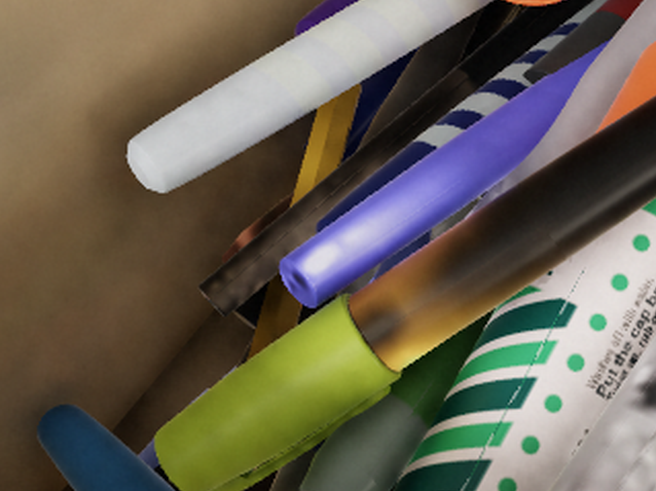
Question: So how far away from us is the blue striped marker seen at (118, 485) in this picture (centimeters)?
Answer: 17.3 centimetres.

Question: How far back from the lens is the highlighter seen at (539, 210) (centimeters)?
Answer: 13.4 centimetres.

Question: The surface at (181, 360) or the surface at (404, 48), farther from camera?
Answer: The surface at (181, 360).

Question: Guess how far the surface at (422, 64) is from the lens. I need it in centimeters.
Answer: 19.4 centimetres.

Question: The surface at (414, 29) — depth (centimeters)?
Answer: 17.1 centimetres.

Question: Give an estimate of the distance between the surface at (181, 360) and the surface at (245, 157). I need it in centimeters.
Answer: 4.7 centimetres.

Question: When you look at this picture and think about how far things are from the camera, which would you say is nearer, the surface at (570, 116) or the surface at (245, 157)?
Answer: The surface at (570, 116).

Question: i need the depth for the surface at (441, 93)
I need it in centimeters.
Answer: 18.6 centimetres.

